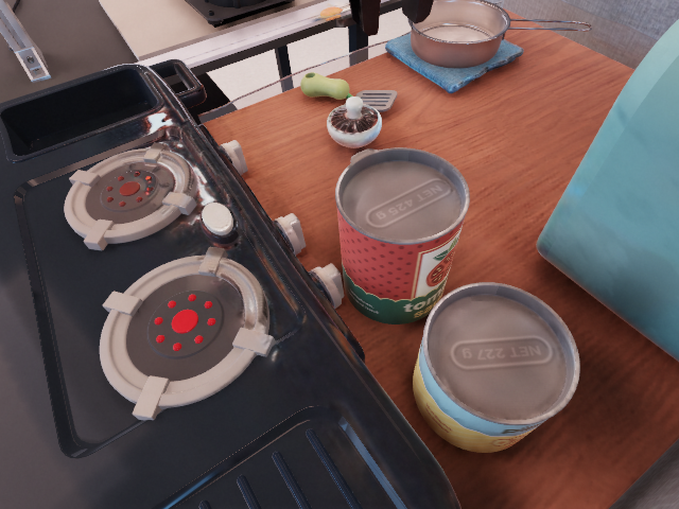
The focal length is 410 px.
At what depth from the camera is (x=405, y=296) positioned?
0.218m

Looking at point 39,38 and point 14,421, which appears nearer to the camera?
point 14,421

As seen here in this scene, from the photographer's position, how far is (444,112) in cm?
36.8

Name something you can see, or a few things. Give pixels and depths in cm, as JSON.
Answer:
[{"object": "tomato tin", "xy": [408, 194], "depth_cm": 20.8}, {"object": "blue cloth", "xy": [503, 57], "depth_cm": 39.9}, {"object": "silver metal pan", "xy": [476, 31], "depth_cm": 43.0}]

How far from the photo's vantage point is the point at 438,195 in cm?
20.6

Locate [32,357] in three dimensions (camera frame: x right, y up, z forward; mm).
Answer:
(-148, -50, 198)

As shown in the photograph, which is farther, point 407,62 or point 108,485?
point 407,62

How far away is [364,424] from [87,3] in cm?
68.2

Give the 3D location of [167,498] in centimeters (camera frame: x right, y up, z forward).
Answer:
(-6.7, -9.5, 15.9)

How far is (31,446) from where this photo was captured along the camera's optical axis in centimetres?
17.3

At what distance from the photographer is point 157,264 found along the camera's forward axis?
0.761ft

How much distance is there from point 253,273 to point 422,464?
0.415ft

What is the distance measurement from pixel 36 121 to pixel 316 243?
10.43 inches

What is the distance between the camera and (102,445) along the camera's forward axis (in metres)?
0.173

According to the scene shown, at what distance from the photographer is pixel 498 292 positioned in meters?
0.196

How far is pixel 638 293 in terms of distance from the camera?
0.653 ft

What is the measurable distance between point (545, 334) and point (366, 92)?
0.285m

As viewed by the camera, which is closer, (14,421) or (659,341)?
(14,421)
